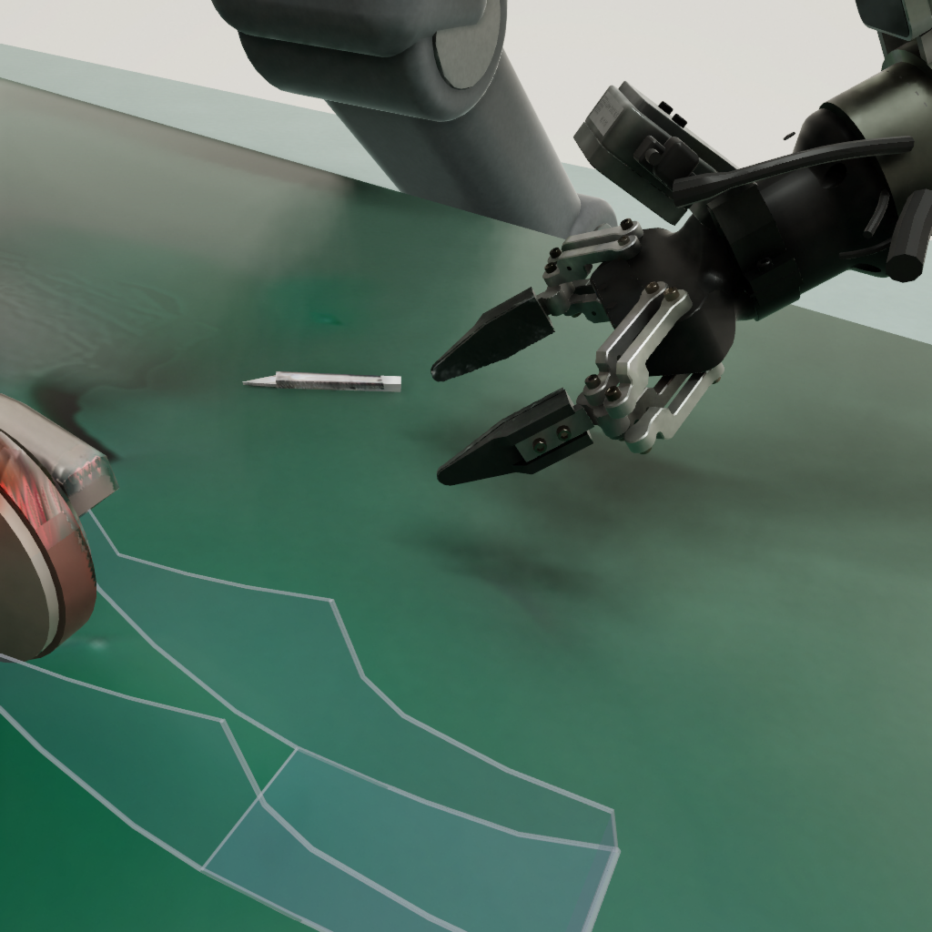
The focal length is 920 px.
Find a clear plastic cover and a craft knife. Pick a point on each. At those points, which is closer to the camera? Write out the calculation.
Clear plastic cover: pixel (360, 836), depth ≈ 27.1 cm
Craft knife: pixel (379, 382), depth ≈ 50.0 cm
Compare the depths: 27.1 < 50.0
Closer to the camera: clear plastic cover
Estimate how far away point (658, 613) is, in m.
0.359
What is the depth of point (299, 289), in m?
0.616
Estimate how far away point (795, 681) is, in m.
0.332
